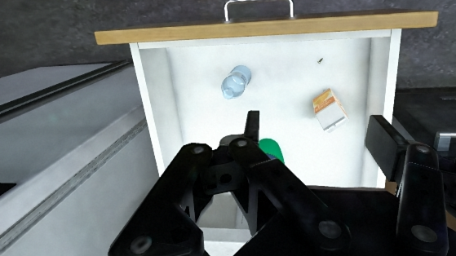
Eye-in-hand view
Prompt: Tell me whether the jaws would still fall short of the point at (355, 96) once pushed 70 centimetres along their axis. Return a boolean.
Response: false

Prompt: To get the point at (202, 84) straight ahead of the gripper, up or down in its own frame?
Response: down

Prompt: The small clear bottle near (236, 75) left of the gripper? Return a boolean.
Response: true

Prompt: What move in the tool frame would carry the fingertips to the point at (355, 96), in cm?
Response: right by 13.8, then down by 10.2, then forward by 31.4

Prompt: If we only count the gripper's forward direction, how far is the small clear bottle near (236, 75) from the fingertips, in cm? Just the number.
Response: 26.4

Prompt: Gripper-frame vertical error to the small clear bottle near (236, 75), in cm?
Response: down by 4.8

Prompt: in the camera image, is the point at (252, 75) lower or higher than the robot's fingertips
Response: higher

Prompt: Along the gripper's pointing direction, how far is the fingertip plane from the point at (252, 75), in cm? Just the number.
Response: 33.3

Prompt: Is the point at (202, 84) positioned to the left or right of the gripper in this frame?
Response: left

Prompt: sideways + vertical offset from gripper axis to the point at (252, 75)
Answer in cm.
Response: left by 5.2, then down by 6.8

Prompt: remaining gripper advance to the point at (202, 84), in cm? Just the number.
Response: 34.2

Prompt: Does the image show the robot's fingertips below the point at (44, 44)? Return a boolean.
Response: true

